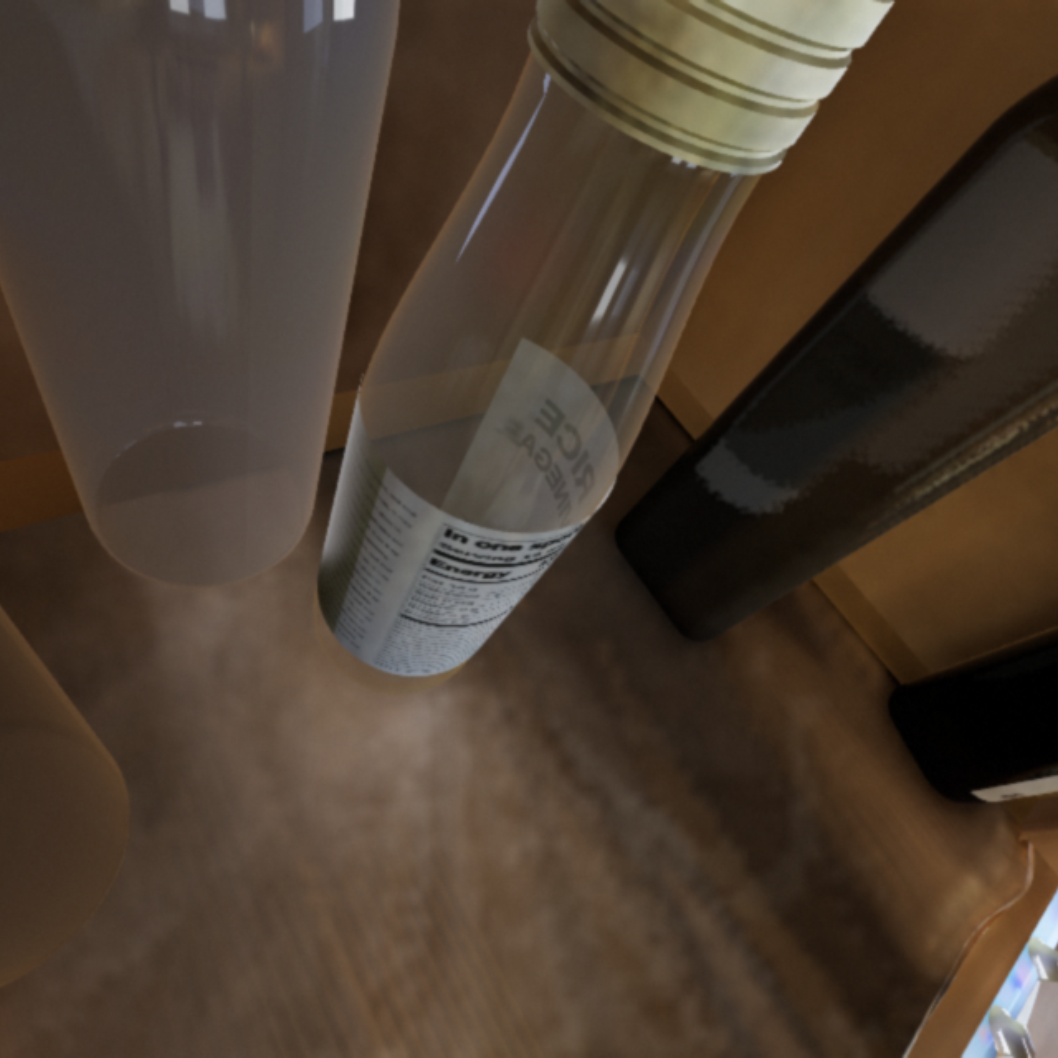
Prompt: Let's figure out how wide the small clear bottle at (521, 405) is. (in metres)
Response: 0.046m

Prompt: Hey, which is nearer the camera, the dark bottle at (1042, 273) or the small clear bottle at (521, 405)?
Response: the small clear bottle

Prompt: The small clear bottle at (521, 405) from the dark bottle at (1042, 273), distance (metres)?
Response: 0.114m

